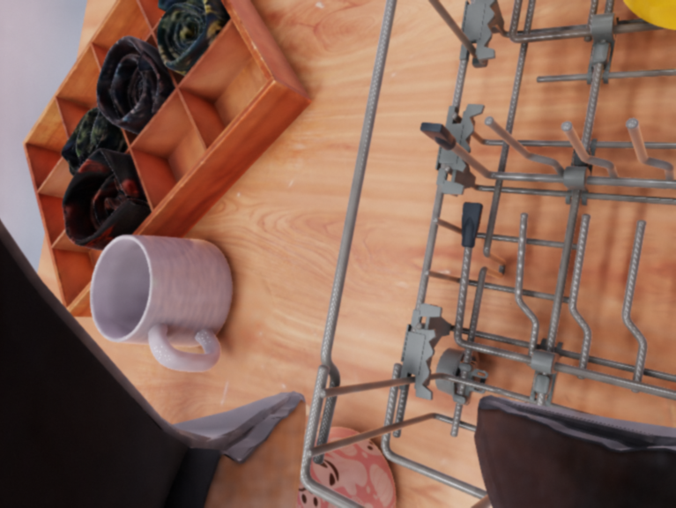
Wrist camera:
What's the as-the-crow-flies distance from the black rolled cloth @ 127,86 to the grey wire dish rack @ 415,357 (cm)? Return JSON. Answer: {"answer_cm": 43.1}
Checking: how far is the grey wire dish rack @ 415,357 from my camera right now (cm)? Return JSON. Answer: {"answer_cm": 27.7}
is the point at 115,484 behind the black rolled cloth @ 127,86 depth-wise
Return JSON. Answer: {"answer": false}
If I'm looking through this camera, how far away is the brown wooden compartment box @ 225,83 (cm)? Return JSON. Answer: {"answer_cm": 50.3}
